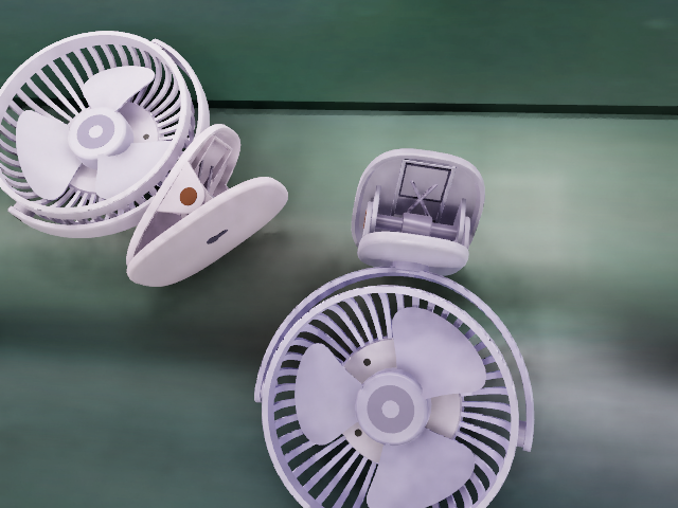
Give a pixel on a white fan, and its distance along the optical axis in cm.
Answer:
(439, 202), 44.1 cm

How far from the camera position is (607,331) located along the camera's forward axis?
0.470 meters

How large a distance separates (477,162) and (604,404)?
7.00 inches

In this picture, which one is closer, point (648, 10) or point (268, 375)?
point (268, 375)

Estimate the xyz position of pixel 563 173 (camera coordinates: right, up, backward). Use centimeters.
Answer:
(15.0, 5.4, -50.9)

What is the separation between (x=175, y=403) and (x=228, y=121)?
0.205 m

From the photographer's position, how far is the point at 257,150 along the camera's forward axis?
21.27 inches

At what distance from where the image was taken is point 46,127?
1.704ft

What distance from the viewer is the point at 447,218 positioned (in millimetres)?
452

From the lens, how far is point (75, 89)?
56.2cm

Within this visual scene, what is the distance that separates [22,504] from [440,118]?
37.3 centimetres

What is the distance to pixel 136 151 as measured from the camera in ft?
1.698

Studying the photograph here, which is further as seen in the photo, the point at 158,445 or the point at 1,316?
the point at 1,316

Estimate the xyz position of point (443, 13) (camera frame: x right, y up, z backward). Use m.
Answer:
(0.075, 0.174, -0.549)

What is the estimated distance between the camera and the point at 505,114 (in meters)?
0.528

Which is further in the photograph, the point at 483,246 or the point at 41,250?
the point at 41,250

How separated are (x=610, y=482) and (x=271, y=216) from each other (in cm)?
26.2

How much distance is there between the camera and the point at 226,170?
508 millimetres
